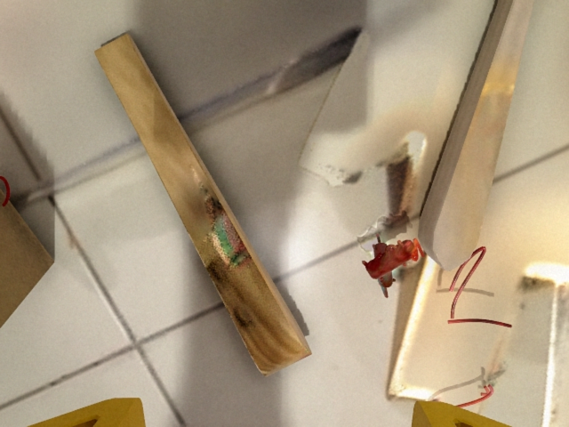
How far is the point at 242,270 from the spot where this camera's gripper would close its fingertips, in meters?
0.180

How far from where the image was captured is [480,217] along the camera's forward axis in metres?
0.266

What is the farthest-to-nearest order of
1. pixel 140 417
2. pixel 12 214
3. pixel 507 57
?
pixel 12 214 → pixel 507 57 → pixel 140 417

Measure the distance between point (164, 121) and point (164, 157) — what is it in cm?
1.7

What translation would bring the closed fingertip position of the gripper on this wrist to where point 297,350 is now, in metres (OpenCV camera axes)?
(0.008, 0.036, 0.187)

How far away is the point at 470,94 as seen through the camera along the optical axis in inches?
10.61

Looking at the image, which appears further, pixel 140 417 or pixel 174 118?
pixel 174 118

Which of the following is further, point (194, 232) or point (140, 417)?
point (194, 232)

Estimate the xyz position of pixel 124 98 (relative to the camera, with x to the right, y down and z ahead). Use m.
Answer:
(-0.075, -0.054, 0.259)

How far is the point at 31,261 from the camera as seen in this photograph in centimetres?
27.0

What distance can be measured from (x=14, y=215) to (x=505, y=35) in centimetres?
25.5

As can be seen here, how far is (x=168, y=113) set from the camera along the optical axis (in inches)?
10.29

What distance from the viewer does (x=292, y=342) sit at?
279mm

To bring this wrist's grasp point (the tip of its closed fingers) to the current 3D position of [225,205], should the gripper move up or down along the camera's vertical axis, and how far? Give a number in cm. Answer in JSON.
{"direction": "up", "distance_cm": 3.9}

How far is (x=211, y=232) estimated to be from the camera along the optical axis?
269mm

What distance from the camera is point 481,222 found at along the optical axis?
0.877 ft

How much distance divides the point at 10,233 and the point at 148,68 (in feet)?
0.342

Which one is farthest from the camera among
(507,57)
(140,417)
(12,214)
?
(12,214)

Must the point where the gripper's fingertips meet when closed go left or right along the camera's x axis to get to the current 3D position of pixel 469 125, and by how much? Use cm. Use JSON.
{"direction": "right", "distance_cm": 8.9}

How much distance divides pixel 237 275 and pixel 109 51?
0.402ft

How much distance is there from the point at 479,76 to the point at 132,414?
23.6cm

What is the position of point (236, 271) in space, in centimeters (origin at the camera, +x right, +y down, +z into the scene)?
(-2.4, 2.9, 27.2)

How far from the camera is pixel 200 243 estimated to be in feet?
0.886

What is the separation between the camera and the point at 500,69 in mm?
255

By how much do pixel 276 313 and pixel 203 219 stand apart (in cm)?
6.0

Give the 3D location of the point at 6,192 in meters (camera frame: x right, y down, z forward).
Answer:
(-0.139, -0.010, 0.274)

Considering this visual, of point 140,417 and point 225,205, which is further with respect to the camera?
point 225,205
